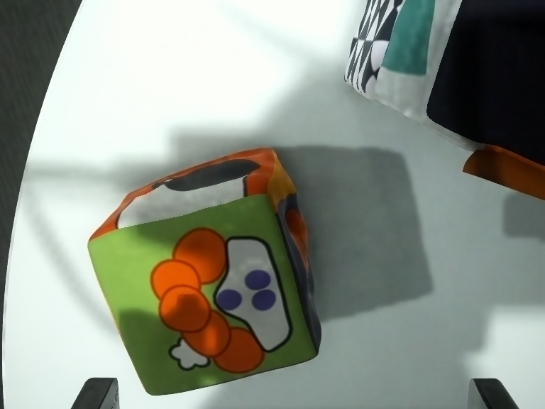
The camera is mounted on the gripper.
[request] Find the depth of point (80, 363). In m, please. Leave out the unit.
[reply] 0.355
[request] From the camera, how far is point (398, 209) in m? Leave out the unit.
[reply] 0.330
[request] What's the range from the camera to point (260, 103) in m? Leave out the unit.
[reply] 0.316
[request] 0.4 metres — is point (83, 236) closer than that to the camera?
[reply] yes
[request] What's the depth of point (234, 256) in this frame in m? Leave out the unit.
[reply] 0.253
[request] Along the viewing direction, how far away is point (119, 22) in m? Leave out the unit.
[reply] 0.307
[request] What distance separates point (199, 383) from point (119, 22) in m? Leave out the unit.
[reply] 0.171
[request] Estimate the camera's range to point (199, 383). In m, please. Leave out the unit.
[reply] 0.269
